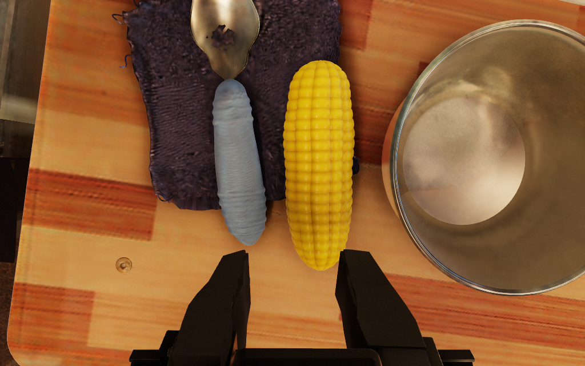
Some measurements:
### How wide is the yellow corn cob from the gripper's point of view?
31 mm.

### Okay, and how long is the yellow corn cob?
94 mm.

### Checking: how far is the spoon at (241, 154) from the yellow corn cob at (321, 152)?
40 mm.

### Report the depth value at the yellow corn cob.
158 mm.

